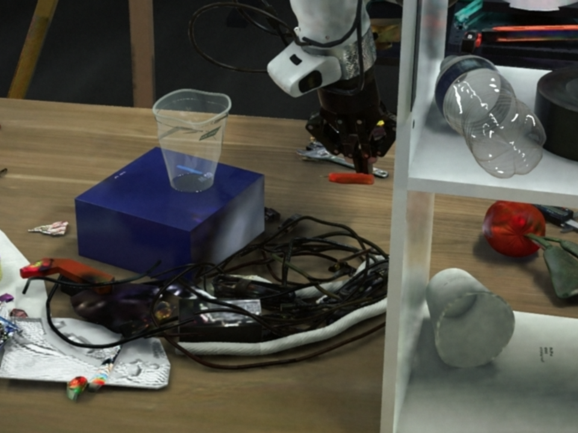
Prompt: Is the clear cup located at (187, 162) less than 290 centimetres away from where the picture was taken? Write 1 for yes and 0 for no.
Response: 1

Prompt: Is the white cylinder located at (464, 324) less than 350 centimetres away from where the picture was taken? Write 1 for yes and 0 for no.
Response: 1

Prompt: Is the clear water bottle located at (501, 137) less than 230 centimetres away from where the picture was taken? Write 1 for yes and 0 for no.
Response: 1

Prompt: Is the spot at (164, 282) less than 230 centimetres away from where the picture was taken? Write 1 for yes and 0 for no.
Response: 1

